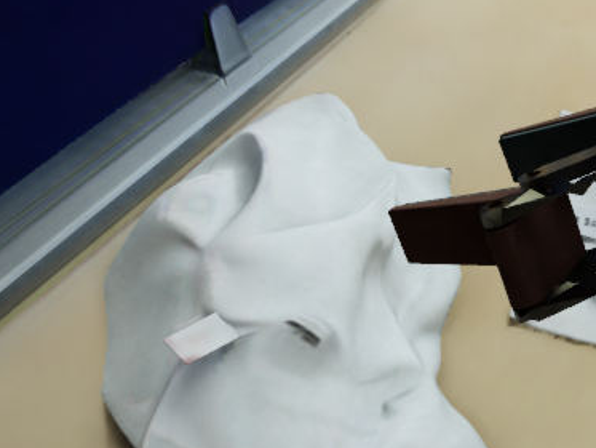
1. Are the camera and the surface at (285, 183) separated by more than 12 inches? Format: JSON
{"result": true}
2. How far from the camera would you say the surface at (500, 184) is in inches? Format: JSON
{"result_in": 23.1}
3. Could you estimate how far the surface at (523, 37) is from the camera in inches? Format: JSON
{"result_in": 31.1}
